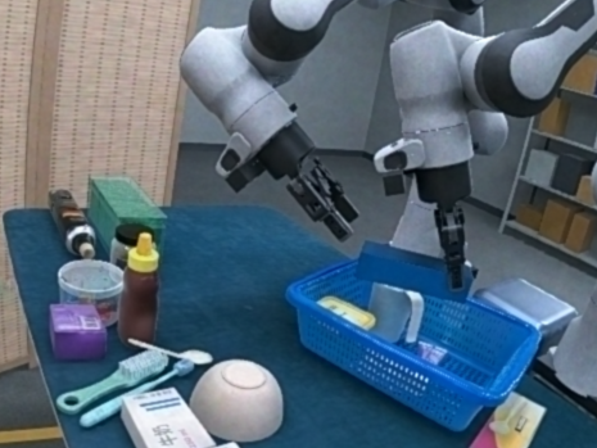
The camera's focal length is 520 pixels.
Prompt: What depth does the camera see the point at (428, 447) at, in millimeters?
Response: The camera is separated from the point at (428, 447) by 615mm.

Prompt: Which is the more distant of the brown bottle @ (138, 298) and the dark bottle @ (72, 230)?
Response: Comparing the dark bottle @ (72, 230) and the brown bottle @ (138, 298), the more distant object is the dark bottle.

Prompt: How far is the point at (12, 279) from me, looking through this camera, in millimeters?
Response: Seen from the camera, the point at (12, 279) lies at a depth of 1394mm.

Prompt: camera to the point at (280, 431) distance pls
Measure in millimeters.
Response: The point at (280, 431) lies at roughly 597mm from the camera.

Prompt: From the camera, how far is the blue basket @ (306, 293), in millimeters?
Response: Along the camera's viewing axis, the blue basket @ (306, 293) is 779mm out.

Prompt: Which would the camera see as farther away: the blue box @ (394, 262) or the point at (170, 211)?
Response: Comparing the blue box @ (394, 262) with the point at (170, 211), the object at greater depth is the point at (170, 211).

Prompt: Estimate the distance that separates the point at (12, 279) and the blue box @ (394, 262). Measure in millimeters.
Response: As the crow flies, the point at (12, 279) to the blue box @ (394, 262) is 1229mm.

